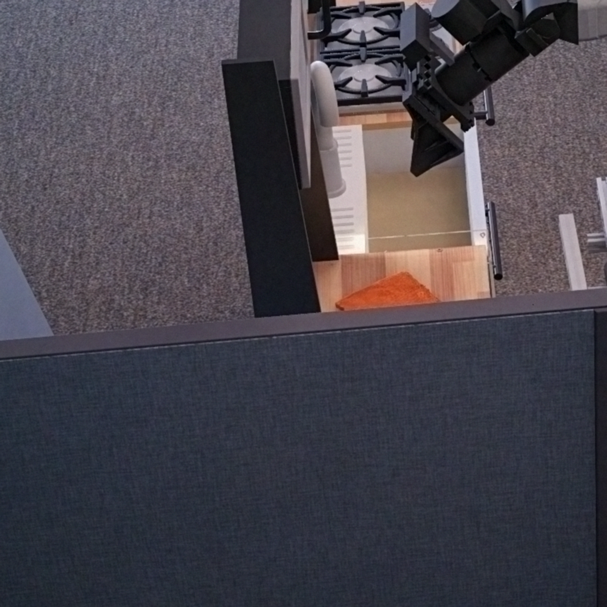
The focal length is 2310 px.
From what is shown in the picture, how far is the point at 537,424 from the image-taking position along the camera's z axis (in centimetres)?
272.6

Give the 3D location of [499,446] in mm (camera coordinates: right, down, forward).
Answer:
(234, 171, 2748)

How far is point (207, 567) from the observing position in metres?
2.871

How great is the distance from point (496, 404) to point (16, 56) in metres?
2.237

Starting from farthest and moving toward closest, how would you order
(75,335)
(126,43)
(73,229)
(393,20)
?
(126,43), (73,229), (393,20), (75,335)

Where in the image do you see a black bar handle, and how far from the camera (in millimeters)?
(495, 247), 3717 millimeters

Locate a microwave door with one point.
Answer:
(301, 115)

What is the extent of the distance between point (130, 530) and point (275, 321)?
363 millimetres

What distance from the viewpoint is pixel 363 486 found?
2785 mm

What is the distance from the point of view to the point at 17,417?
2.694 metres

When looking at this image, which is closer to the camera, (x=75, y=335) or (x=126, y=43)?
(x=75, y=335)

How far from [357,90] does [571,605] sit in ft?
2.936

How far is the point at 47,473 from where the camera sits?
2.756 meters

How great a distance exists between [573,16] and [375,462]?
0.578 metres

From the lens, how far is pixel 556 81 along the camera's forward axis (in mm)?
4437

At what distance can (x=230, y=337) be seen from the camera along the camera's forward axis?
2.626 m

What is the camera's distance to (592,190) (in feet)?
13.573

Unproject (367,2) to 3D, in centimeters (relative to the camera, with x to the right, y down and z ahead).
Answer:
(10.1, -47.9, 368.4)

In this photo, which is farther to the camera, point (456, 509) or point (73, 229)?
point (73, 229)
